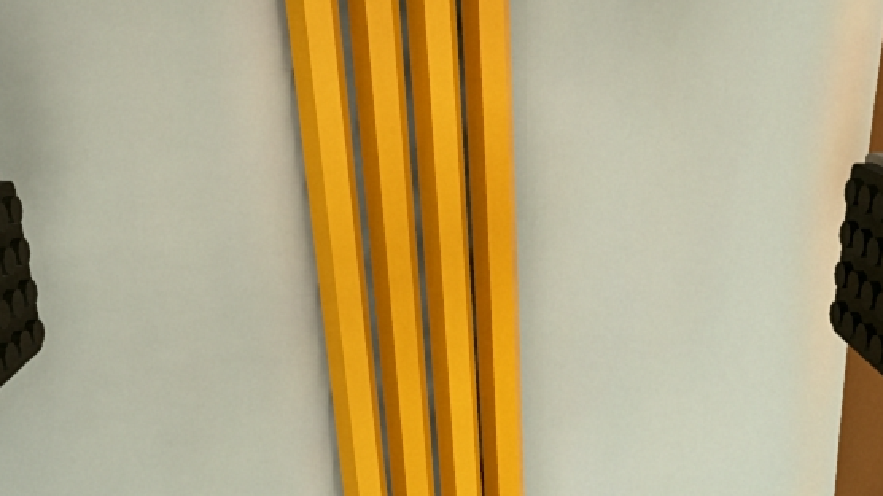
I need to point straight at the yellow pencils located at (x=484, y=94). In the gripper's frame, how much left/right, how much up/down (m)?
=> The gripper should go 0.007 m right and 0.013 m up.
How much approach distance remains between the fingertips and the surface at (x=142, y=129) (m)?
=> Estimated 0.021 m.
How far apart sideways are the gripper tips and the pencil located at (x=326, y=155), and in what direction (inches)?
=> For the pencil located at (x=326, y=155): 0.7 in left.
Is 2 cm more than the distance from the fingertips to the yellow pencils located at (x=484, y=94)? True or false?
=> false
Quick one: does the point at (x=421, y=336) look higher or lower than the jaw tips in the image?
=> The point at (x=421, y=336) is lower in the image.
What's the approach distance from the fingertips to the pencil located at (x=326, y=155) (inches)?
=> I'd say 0.9 in.
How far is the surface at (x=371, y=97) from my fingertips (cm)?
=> Something like 3.1 cm.
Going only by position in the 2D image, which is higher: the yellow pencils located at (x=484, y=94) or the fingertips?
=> The yellow pencils located at (x=484, y=94) is higher in the 2D image.
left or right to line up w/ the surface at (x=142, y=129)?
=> Left, as far as I can tell.
